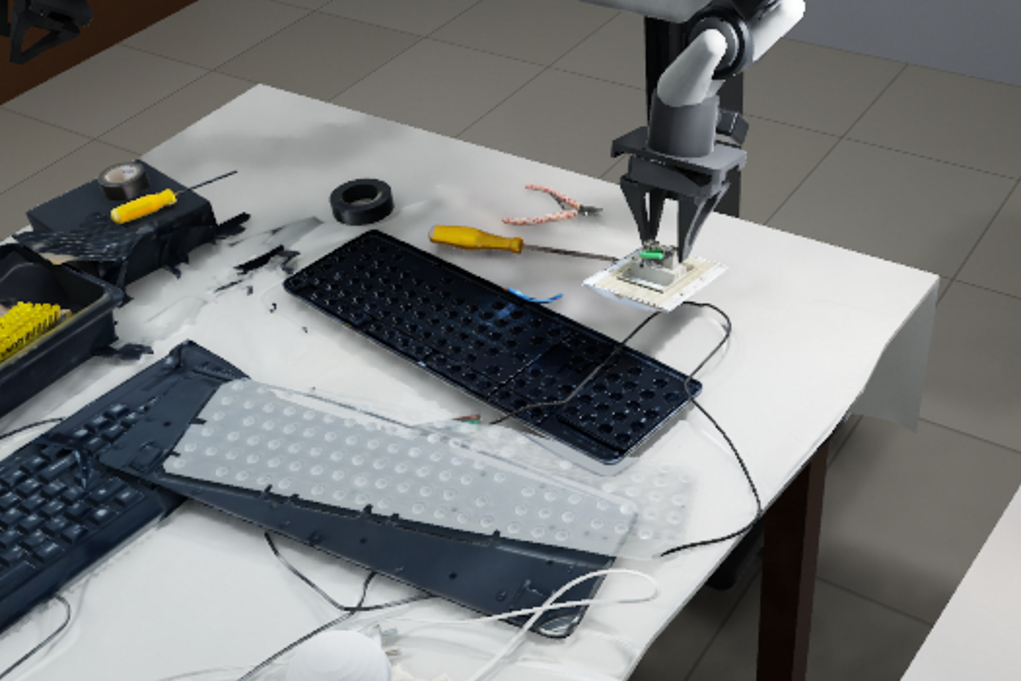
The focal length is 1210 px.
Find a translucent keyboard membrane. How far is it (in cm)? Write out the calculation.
Location: (638, 506)
Endpoints: (204, 423), (688, 518)
Size in the image = √((688 - 204)² + (518 - 423)²) = 493 px
True size ≈ 42.1 cm
Depth = focal length × true size / size in the image = 1210 × 42.1 / 493 = 103.3 cm
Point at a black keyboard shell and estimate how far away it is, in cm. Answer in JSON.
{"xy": [555, 349], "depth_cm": 110.9}
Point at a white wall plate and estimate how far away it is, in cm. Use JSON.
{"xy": [654, 279], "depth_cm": 107.9}
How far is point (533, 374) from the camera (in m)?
1.080
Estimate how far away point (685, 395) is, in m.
1.042
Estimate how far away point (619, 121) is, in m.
2.928
